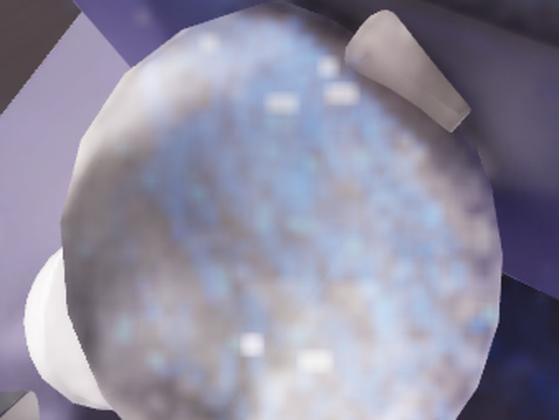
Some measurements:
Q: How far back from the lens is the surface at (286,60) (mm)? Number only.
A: 100
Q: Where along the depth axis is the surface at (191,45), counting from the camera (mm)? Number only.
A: 102
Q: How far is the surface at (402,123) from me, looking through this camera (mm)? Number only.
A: 105
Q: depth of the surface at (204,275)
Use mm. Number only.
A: 91
